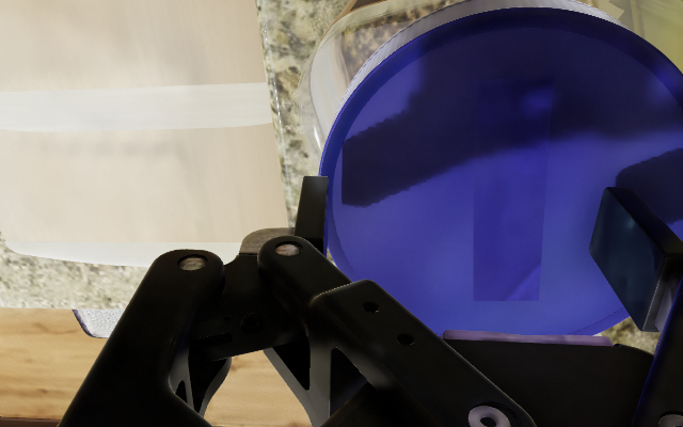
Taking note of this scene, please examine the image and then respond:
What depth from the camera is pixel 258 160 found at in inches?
18.25

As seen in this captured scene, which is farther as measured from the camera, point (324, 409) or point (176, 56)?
point (176, 56)

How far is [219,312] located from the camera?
0.373 ft

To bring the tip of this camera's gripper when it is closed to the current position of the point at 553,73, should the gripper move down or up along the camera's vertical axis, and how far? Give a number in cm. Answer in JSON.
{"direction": "up", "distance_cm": 3.2}

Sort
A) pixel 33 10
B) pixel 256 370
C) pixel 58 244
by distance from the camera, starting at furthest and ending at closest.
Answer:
pixel 256 370 > pixel 58 244 > pixel 33 10

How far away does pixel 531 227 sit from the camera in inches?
6.78

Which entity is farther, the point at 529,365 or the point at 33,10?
the point at 33,10

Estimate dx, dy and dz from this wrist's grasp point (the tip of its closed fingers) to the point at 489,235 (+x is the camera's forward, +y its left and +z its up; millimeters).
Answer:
(4, -10, -12)

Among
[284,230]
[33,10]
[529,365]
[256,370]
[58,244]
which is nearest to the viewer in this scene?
[529,365]

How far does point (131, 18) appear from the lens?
422 millimetres

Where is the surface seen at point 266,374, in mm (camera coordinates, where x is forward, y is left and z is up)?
(1771, 232, -495)

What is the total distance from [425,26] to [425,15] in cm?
1.3

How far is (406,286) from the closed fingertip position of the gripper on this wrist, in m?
0.04

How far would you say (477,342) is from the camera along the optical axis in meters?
0.10

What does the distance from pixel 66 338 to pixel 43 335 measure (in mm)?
78

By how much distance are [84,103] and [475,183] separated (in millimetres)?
388

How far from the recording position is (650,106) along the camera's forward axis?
151 millimetres

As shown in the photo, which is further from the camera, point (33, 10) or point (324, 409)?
point (33, 10)

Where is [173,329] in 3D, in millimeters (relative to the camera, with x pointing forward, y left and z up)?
(95, 28, -19)

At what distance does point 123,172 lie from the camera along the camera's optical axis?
0.48m

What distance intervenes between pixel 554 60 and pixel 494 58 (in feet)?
0.05

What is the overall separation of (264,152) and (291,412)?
154.1 cm

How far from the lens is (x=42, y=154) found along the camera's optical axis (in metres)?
0.49

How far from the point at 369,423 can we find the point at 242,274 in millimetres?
48

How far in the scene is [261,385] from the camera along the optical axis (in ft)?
5.89

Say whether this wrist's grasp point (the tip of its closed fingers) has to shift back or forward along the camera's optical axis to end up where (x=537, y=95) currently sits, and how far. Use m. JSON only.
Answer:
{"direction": "back", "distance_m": 0.018}

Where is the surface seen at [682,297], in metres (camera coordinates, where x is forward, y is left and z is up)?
(0.100, -0.059, -0.015)
